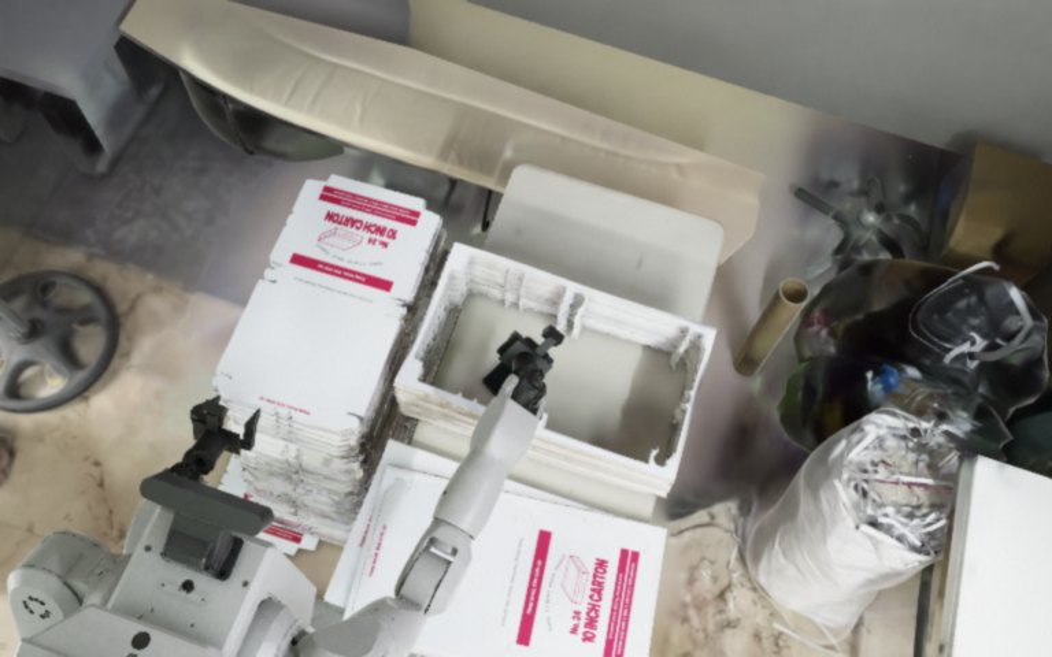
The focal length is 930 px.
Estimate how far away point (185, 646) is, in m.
1.19
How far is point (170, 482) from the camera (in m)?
1.25
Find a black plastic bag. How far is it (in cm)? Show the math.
Location: (903, 305)
Edge pixels: (819, 292), (1046, 356)
Apparent size = √((1046 − 819)² + (356 − 292)²) = 236 px
Actual size ≈ 65.3 cm
Depth = focal length × actual size / apparent size = 930 × 65.3 / 236 = 257.3 cm
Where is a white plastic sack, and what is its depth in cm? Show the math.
Location: (870, 523)
Edge pixels: (813, 451), (913, 574)
Apparent size = √((913 − 813)² + (574 − 451)²) = 159 px
Actual size ≈ 39.0 cm
Depth = focal length × actual size / apparent size = 930 × 39.0 / 159 = 228.1 cm
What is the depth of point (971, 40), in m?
3.02
